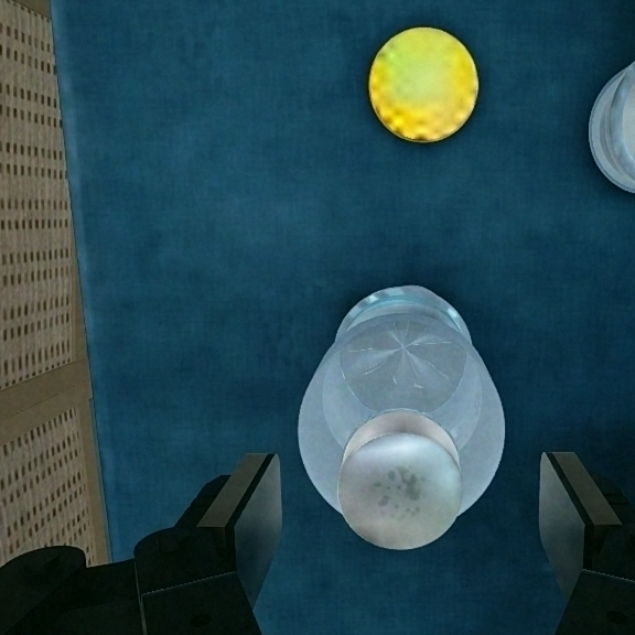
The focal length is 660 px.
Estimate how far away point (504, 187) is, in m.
0.305
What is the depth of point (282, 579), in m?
0.338
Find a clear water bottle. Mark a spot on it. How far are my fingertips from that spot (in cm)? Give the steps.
Where the fingertips would meet: at (410, 495), depth ≈ 15.1 cm
Clear water bottle: at (431, 342), depth ≈ 18.6 cm
Forward = object depth - fingertip depth = 18.6 - 15.1 = 3.5 cm
Right of the fingertips ≈ 0.6 cm
Down from the fingertips ≈ -3.4 cm
Total distance = √(forward² + right² + down²) = √(3.5² + 0.6² + (-3.4)²) = 4.9 cm
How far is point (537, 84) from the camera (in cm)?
29.7
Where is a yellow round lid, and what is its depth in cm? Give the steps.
Location: (441, 71)
Opposite edges: (423, 27), (423, 142)
Span in pixels = 142 - 27 = 115 px
Physical span ≈ 4.8 cm
Depth = focal length × physical span / span in pixels = 660 × 4.8 / 115 = 27.5 cm
